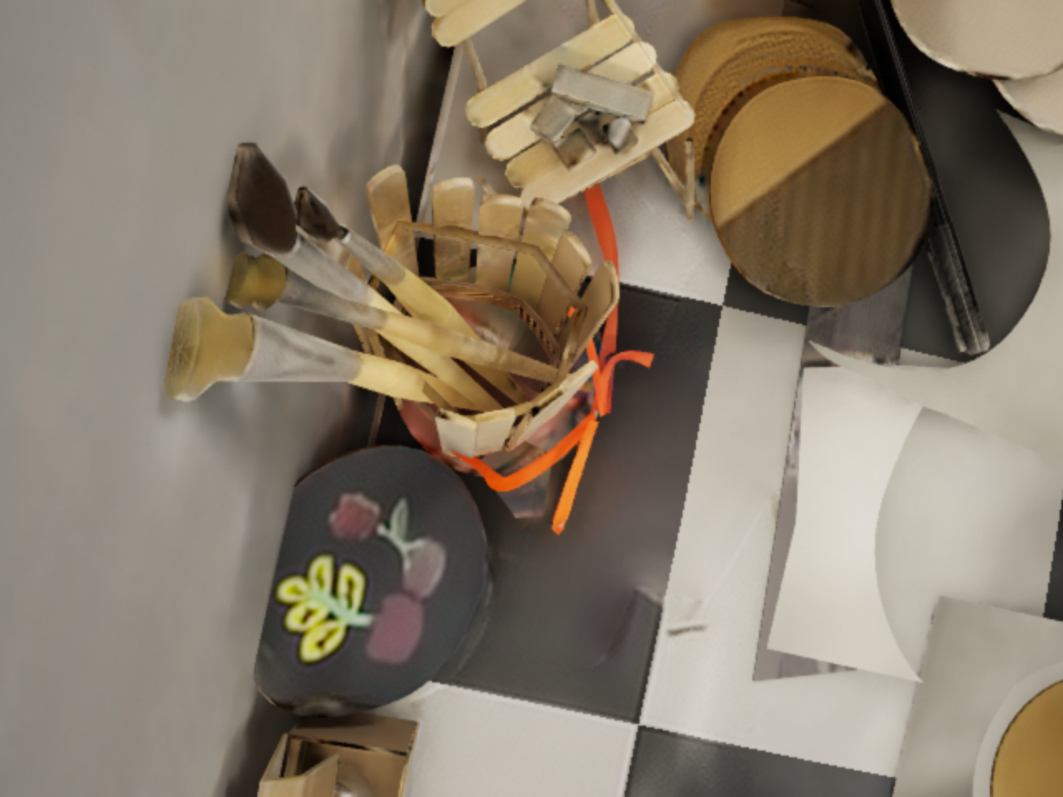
**Question:** Quick one: is the cardboard disc @ <804, 178> under 30 millimetres wide? Reply YES or NO.
**Answer:** NO

**Question:** Can you measure the thin rectangular sheet @ <969, 711> to the white paper scrap @ <859, 427>?
**Answer:** 102 millimetres

**Question:** Which is further off, the white paper scrap @ <859, 427> or the painted black disc @ <331, 613>?
**Answer:** the white paper scrap

